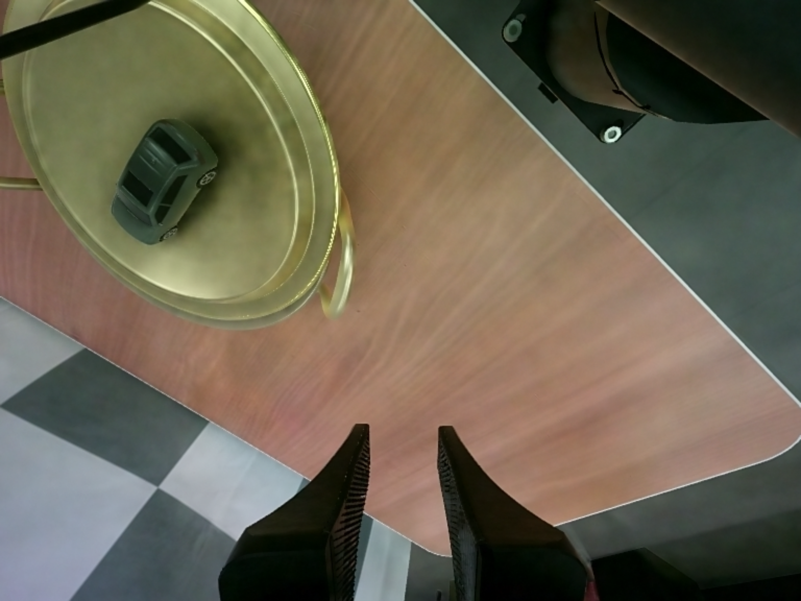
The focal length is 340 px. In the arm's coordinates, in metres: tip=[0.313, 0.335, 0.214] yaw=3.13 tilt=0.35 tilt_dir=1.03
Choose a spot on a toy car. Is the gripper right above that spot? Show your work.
Toy car: pixel (163, 155)
Where the gripper would land: (433, 290)
Gap right in the picture ~ -0.108 m
Gap up in the picture ~ 0.108 m
Picture right, in the arm's axes = (cos(yaw), sin(yaw)) = (cos(3.13), sin(3.13)) = (-1.000, 0.012)
Picture up, in the arm's axes = (-sin(yaw), cos(yaw)) = (-0.012, -1.000)
Move = gap right * picture right + gap up * picture up = -0.108 * (-1.000, 0.012) + 0.108 * (-0.012, -1.000) = (0.107, -0.109) m
Target = tip + move = (0.313, 0.335) + (0.107, -0.109) = (0.420, 0.226) m
Length of the move = sqrt(0.107**2 + (-0.109)**2) = 0.153 m
Lined up (within 0.02 m)? 0.153 >= 0.02, so no
